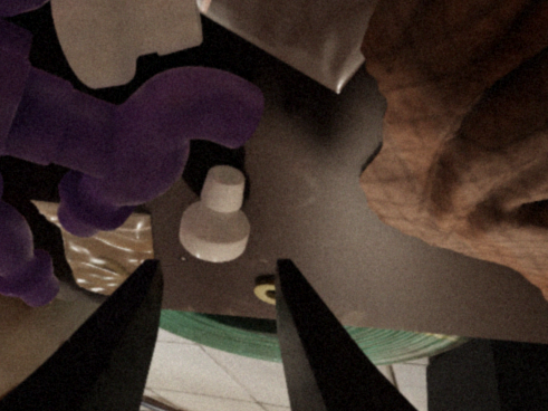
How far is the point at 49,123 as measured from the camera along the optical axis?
0.09m

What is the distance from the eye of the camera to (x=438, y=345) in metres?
0.22

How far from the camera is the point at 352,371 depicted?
2.95 inches

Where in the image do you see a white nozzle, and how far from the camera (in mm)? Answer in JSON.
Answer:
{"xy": [98, 10], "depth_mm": 80}

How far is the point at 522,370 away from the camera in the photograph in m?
0.39

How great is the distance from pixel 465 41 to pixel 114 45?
0.07 m

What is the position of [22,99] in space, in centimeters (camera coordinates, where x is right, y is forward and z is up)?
(-5.8, 8.8, 2.4)

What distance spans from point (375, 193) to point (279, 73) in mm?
49

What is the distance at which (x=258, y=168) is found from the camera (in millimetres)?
134

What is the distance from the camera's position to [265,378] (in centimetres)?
70.3

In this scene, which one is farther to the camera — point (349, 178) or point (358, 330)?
point (358, 330)

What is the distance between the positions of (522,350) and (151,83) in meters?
0.44

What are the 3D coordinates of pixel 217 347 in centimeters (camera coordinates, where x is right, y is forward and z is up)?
(-4.4, 29.8, -10.9)

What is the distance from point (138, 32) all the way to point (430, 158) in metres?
0.08

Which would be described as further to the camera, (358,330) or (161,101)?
(358,330)

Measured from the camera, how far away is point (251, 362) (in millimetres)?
653

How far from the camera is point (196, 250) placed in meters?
0.13

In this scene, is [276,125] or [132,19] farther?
[276,125]
